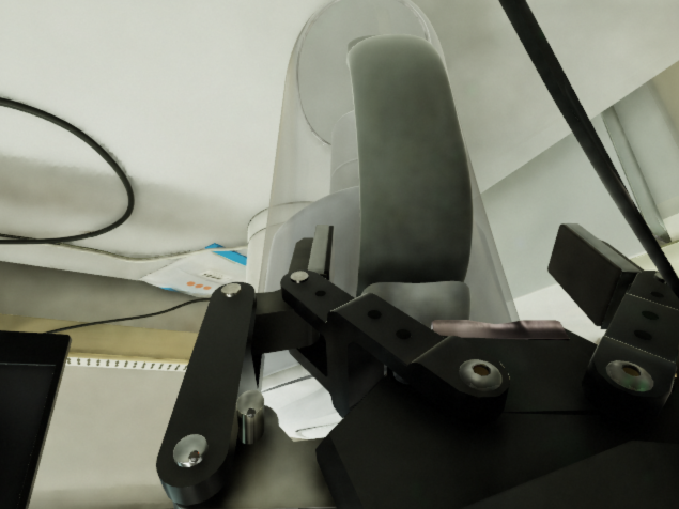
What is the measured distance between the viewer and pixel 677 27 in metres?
0.29

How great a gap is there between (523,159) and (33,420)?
0.49 metres

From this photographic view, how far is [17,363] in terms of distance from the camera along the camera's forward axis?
0.30 metres

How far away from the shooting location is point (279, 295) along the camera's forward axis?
0.376 feet

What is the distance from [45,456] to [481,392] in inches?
28.21

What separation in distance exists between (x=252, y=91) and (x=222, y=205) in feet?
0.61

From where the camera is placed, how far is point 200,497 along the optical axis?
0.06 m

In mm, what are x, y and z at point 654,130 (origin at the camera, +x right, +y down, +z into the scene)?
(267, -105, 337)

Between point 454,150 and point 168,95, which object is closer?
point 454,150

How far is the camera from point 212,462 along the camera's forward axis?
65 millimetres

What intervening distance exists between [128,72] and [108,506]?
1.953ft

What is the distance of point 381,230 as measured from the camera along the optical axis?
11.0 centimetres

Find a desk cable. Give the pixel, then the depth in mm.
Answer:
[102, 150], 382 mm

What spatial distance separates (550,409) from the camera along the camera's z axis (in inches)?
2.89

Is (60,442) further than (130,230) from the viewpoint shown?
Yes

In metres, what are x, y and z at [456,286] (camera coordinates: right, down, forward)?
(0.032, 0.009, 0.110)

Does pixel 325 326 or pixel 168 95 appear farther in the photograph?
pixel 168 95

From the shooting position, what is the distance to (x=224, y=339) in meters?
0.09
